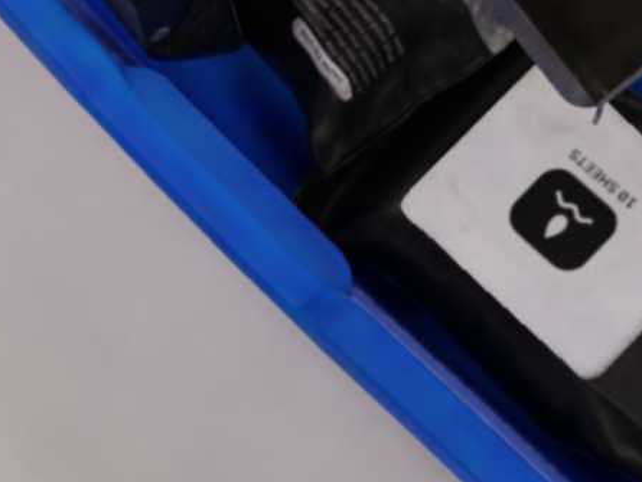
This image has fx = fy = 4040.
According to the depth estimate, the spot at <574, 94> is 81.1 centimetres from the camera.
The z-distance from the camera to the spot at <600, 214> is 96.7 centimetres.
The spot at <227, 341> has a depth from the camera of 100.1 centimetres.
